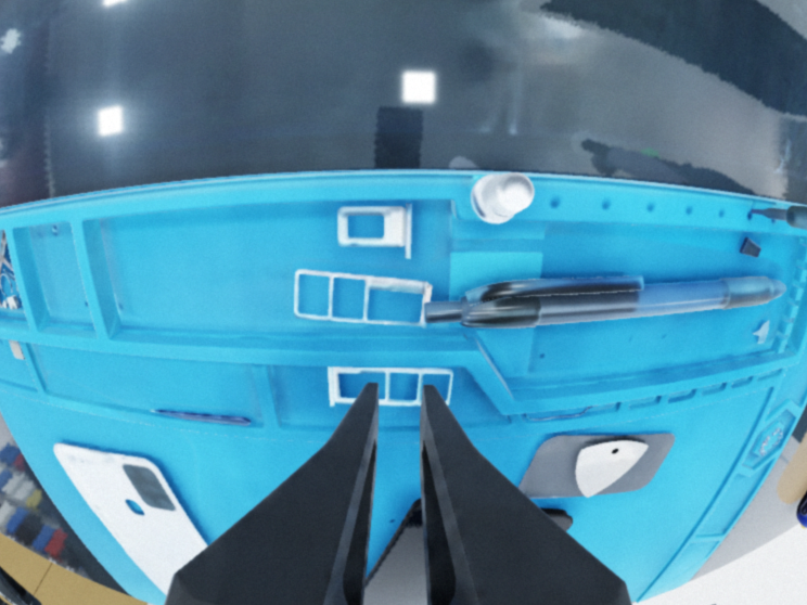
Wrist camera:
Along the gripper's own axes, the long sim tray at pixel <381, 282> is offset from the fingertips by 0.005 meters to the left, 0.029 meters up and 0.015 meters forward.
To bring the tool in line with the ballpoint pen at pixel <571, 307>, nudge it right.
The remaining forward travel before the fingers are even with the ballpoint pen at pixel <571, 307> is 0.006 meters.
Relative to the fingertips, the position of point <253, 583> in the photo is lower.
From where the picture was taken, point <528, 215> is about 0.096 meters away.
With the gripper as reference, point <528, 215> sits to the right.
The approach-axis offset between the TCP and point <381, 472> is 0.006 meters.
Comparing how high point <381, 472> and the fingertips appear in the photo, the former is lower.
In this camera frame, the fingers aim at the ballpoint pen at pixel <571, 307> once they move up.
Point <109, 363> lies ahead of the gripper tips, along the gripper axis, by 0.010 meters.
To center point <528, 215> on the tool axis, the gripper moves 0.032 meters to the right and 0.049 meters up.
